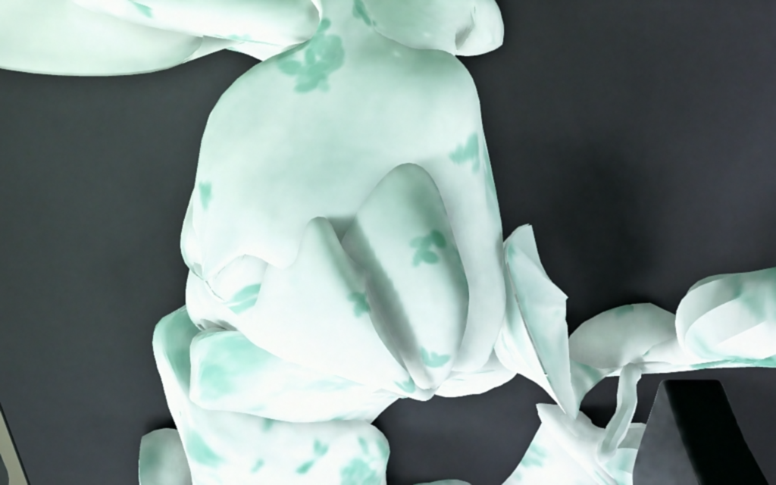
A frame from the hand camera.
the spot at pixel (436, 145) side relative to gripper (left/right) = Right
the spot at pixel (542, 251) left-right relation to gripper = Right
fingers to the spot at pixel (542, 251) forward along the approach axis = 6 cm
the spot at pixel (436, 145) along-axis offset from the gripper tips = 4 cm
